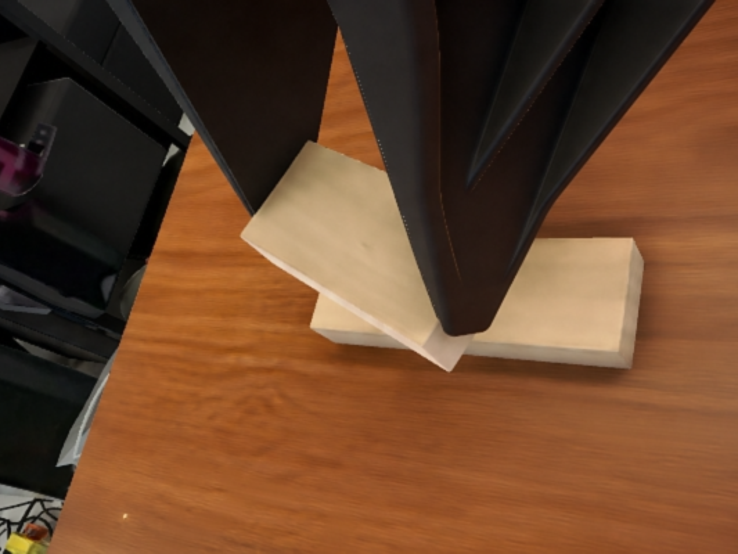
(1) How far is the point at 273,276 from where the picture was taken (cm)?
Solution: Around 24.6 cm
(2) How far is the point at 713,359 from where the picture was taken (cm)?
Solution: Around 16.1 cm
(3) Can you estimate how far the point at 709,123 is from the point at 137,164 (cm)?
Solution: Around 126.2 cm
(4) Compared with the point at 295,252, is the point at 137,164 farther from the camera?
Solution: Yes
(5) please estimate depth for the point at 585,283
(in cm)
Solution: Around 16.9 cm
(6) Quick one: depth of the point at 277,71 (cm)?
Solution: Around 15.8 cm
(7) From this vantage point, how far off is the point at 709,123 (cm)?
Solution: Around 18.5 cm
